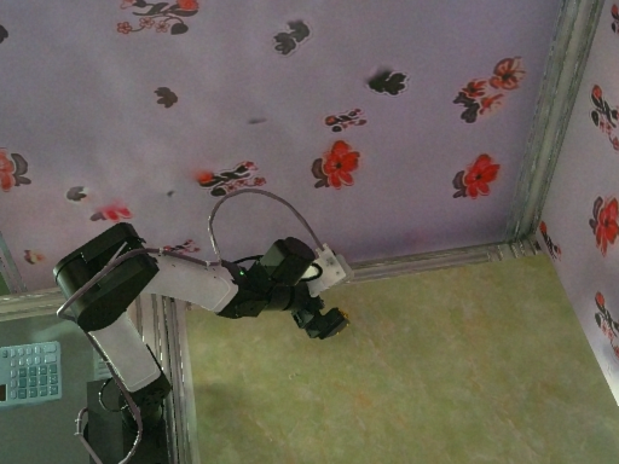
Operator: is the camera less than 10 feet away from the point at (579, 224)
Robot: Yes.
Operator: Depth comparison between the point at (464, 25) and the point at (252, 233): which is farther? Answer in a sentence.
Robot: As for the point at (464, 25) and the point at (252, 233), the farther away is the point at (252, 233).
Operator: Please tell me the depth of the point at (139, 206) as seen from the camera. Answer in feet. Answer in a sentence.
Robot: Looking through the camera, the point at (139, 206) is about 4.9 feet away.
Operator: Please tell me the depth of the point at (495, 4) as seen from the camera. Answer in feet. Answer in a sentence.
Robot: Relative to the camera, the point at (495, 4) sits at a depth of 4.3 feet.
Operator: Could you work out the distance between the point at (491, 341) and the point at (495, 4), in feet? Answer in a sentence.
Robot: The point at (495, 4) lies at a distance from the point at (491, 341) of about 1.9 feet.
